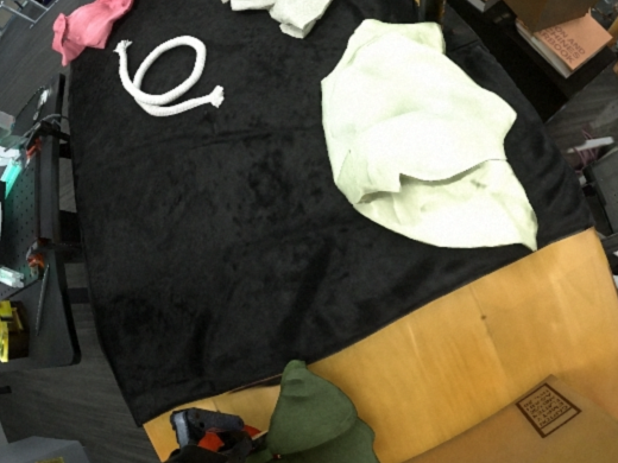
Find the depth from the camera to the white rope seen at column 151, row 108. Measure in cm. About 38.6 centimetres.
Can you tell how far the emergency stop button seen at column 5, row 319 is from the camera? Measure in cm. About 39.0 centimetres.
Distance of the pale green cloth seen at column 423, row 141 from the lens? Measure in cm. About 24.0 centimetres.
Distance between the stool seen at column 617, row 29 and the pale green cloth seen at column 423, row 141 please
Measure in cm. About 106.3 centimetres.
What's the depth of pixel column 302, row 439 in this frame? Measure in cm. About 23.1 centimetres.
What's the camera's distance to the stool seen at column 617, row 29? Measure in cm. About 53.3 centimetres.
